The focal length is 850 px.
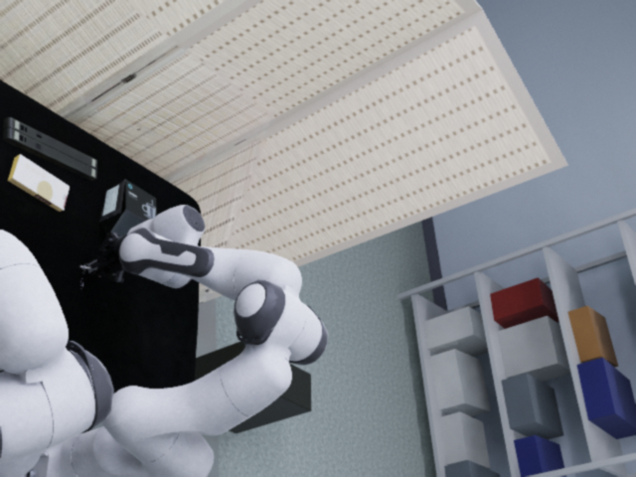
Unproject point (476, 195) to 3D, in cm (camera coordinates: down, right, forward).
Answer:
(-13.5, 49.4, 263.6)

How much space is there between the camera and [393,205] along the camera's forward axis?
107.93 inches

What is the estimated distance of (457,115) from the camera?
8.209ft

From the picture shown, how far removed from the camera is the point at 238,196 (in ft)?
9.445

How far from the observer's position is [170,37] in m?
2.222

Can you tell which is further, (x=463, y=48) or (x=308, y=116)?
(x=308, y=116)

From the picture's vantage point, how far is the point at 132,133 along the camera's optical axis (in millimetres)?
2580

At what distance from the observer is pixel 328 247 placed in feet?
9.559

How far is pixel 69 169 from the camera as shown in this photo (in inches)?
84.72

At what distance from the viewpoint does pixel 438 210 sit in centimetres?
270.5

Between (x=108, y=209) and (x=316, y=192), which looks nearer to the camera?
(x=108, y=209)

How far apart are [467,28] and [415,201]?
59.7 cm

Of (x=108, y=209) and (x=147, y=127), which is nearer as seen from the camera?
(x=108, y=209)

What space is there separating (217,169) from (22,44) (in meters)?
0.750

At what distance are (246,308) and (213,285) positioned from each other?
0.202 m

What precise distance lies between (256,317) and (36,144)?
2.911 ft

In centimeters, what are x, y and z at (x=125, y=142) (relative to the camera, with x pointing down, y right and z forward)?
(-29.7, -59.6, 262.0)
